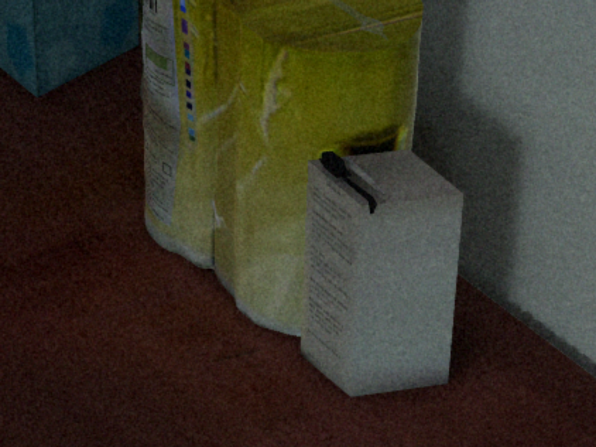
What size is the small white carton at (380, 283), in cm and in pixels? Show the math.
True size ≈ 15.8 cm
Edges: (376, 393), (386, 151)
Size in the image = √((386 − 376)² + (393 − 151)²) = 242 px
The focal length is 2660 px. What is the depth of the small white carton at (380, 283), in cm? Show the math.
Depth = focal length × true size / size in the image = 2660 × 15.8 / 242 = 173.7 cm
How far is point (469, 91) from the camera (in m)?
1.761
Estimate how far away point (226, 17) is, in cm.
166.5
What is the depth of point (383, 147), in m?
1.665
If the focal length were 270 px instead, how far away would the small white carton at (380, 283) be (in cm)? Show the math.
Depth = focal length × true size / size in the image = 270 × 15.8 / 242 = 17.6 cm
